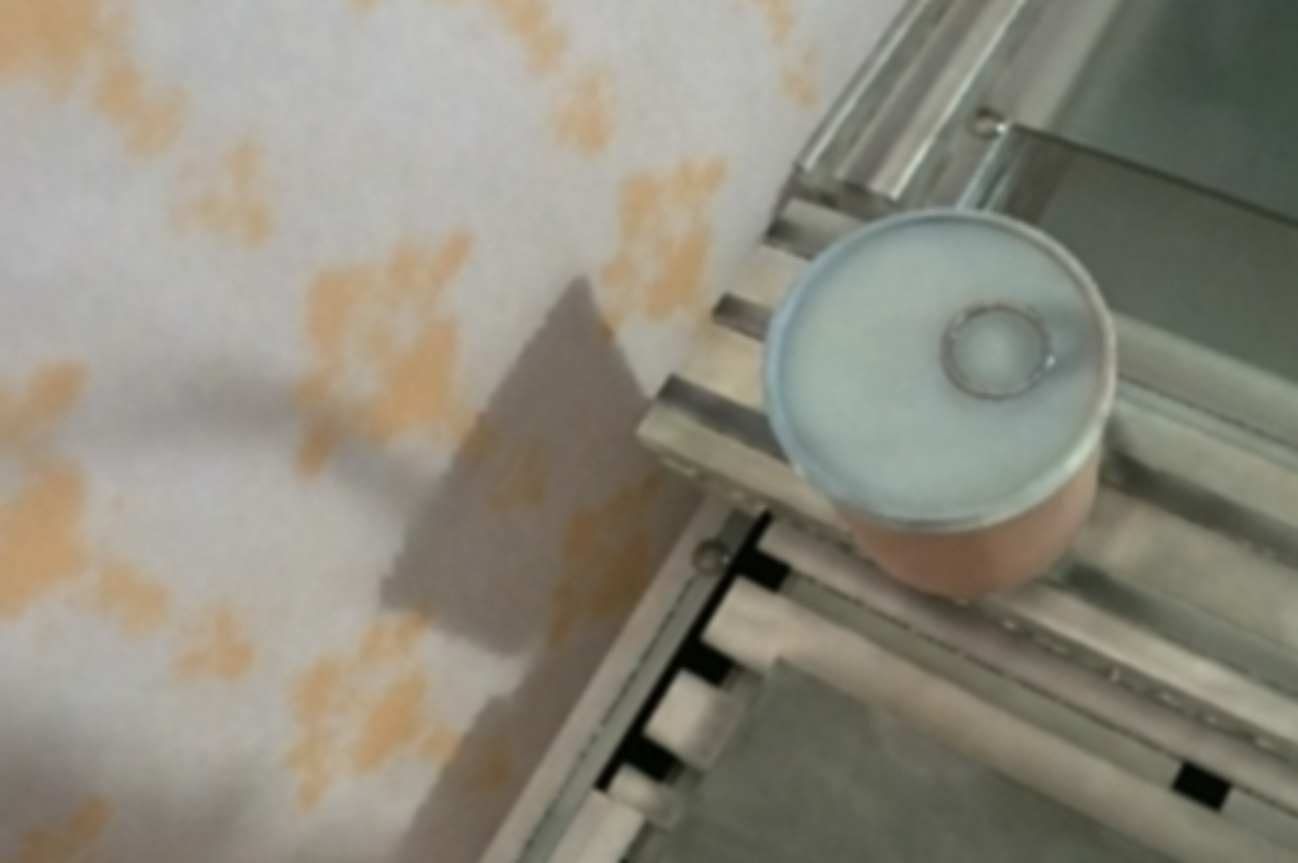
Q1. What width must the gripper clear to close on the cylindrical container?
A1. Around 2.8 inches

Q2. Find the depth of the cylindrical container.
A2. Around 9.6 inches

